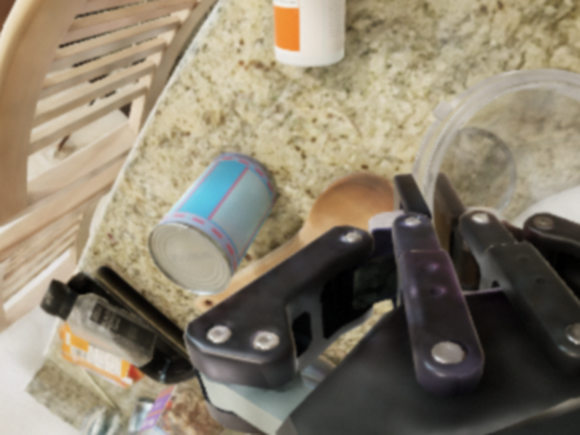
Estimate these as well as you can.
<question>Give me the depth of the wooden chair located at (x=42, y=24). Reply in plain English.</question>
<answer>The depth of the wooden chair located at (x=42, y=24) is 332 mm.</answer>
<question>Of the point at (x=187, y=309) and the can located at (x=236, y=193), which sits deeper in the scene? Reply in plain English.</question>
<answer>In terms of distance to the camera, between the point at (x=187, y=309) and the can located at (x=236, y=193) the larger belongs to the point at (x=187, y=309).</answer>
<question>Tell me the distance from the viewpoint to the point at (x=211, y=179). Reply in plain English.</question>
<answer>Judging by eye, the point at (x=211, y=179) is 375 mm from the camera.</answer>
<question>Please determine whether the point at (x=166, y=128) is closer to the camera than the point at (x=464, y=389).</question>
<answer>No</answer>
<question>I'd like to know the distance between the wooden chair located at (x=42, y=24) and the can located at (x=236, y=193). Reply in plain English.</question>
<answer>The straight-line distance between the wooden chair located at (x=42, y=24) and the can located at (x=236, y=193) is 234 mm.</answer>
